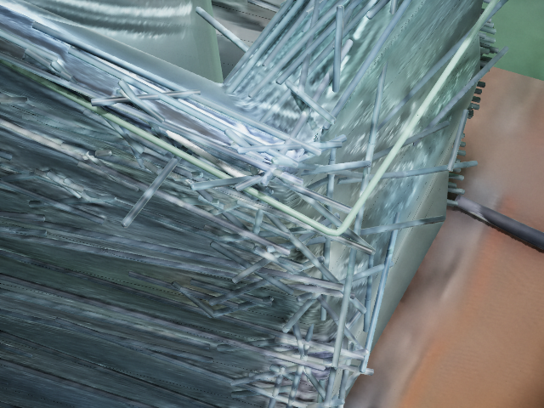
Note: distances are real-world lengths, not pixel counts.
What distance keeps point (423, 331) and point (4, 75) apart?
233 millimetres

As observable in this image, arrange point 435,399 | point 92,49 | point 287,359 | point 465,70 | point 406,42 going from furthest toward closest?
point 435,399 > point 465,70 > point 287,359 > point 406,42 > point 92,49

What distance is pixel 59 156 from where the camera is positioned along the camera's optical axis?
551 millimetres

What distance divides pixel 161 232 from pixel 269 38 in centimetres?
6.6

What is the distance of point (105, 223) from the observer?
566 millimetres

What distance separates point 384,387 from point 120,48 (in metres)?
0.21

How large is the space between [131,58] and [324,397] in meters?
0.14

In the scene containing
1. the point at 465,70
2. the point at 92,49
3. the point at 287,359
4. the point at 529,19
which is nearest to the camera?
the point at 92,49

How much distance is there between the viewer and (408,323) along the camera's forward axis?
2.321 feet

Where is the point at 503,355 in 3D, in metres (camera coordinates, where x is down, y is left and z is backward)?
(0.055, -0.085, -0.696)

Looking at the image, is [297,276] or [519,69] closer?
[297,276]

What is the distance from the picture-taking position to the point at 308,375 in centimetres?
60.0

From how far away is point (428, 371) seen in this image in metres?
0.70

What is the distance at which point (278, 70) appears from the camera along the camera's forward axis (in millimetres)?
533

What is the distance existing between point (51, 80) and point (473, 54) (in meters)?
0.17

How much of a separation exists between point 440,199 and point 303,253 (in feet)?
0.57

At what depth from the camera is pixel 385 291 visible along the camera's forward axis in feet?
2.21

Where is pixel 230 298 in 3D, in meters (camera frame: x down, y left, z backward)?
(0.029, 0.013, -0.580)

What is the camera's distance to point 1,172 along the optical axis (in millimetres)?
565

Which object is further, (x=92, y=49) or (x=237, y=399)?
(x=237, y=399)

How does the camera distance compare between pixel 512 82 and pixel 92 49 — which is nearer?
pixel 92 49

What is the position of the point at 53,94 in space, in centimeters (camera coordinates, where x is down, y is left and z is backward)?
(-3.0, 6.1, -52.9)

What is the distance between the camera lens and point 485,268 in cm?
71.7
